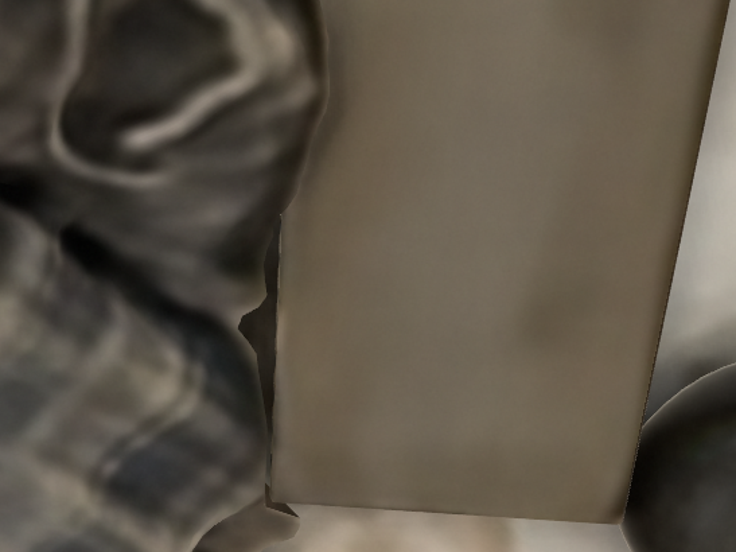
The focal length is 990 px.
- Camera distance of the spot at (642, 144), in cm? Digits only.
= 15.1
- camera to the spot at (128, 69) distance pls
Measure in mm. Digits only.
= 141
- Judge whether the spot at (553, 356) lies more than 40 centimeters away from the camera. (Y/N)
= N.
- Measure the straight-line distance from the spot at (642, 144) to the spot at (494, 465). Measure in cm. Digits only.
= 6.0
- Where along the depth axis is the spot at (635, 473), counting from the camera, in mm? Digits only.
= 175
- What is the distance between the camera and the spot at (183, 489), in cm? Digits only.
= 17.5
